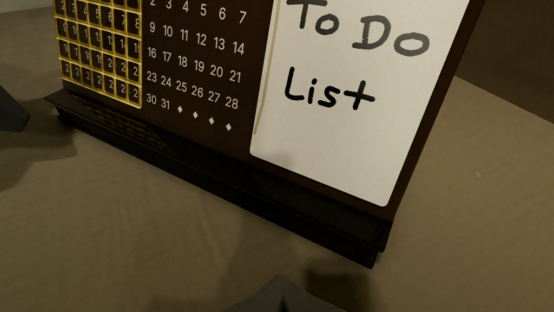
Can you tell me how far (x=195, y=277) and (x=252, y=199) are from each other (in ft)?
0.157

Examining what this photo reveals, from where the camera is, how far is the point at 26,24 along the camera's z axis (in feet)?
1.277

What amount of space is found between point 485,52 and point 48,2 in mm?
583

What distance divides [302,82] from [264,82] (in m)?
0.020

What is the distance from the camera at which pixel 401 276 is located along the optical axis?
0.459 feet

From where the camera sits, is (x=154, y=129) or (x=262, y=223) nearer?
(x=262, y=223)

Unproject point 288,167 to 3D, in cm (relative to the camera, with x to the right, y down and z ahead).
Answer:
(0.6, 0.6, 15.0)

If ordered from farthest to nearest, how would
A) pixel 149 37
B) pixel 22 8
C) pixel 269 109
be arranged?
pixel 22 8
pixel 149 37
pixel 269 109

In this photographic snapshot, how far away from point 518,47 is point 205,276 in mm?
288

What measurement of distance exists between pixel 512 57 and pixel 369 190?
209mm

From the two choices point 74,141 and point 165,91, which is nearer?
point 165,91

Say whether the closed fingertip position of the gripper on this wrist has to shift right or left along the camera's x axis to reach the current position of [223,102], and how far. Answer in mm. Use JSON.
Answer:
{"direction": "left", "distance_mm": 31}

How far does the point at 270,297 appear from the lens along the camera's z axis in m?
0.073

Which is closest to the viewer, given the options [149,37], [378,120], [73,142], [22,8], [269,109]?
[378,120]

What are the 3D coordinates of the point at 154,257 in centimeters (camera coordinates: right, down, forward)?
(-6.2, 5.1, 14.7)

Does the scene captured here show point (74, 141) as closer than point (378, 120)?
No

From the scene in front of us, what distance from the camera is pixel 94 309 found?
129mm

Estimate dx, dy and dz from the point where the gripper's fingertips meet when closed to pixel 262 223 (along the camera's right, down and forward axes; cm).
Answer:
(-1.0, -1.4, 5.0)

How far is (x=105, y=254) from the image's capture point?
14.8cm

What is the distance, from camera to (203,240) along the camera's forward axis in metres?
0.154

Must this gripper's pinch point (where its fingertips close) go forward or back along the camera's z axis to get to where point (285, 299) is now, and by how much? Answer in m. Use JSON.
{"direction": "back", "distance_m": 0.041}

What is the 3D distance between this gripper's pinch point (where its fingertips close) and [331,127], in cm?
7.3

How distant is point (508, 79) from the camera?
24.7 centimetres

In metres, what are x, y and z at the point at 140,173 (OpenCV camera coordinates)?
(-0.090, 0.012, 0.189)

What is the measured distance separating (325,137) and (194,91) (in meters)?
0.083

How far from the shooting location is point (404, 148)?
0.122 m

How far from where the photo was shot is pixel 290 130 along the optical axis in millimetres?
143
